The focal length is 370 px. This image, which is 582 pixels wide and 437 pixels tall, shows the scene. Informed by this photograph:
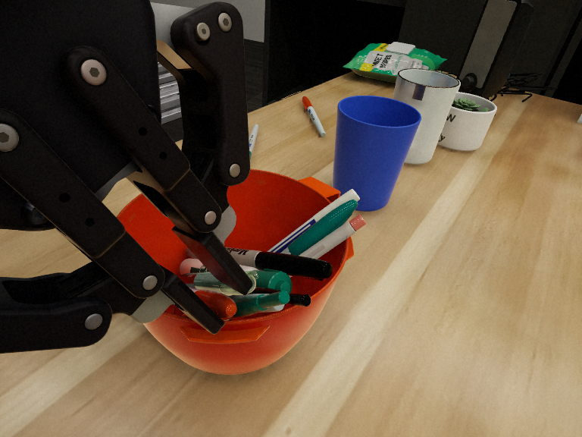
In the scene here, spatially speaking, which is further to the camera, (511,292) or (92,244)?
(511,292)

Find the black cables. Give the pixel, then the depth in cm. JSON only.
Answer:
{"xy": [515, 92], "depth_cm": 72.8}

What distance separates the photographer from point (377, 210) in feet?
1.258

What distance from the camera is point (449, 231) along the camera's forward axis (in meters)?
0.364

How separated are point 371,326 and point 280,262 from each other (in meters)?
0.103

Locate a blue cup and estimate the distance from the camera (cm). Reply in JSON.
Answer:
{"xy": [374, 158], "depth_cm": 33.4}

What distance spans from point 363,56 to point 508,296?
57.8 centimetres

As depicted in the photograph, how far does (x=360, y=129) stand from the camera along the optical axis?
321 millimetres

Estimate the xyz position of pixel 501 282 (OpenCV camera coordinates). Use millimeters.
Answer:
(177, 54, 313)

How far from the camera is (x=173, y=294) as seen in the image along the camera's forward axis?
13.0 centimetres

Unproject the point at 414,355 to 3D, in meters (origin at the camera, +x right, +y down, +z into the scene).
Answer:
(0.084, 0.093, 0.252)

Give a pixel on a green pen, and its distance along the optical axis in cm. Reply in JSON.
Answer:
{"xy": [282, 297], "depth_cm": 14.2}

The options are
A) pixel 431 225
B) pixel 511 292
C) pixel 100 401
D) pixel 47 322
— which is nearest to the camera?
pixel 47 322

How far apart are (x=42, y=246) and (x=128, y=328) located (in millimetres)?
121

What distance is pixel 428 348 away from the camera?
0.257 m

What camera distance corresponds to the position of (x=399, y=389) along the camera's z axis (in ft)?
0.760

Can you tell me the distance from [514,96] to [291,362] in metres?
0.729

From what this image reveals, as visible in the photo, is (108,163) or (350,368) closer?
(108,163)

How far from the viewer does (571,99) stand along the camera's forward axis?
1.380 metres

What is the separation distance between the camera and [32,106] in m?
0.088
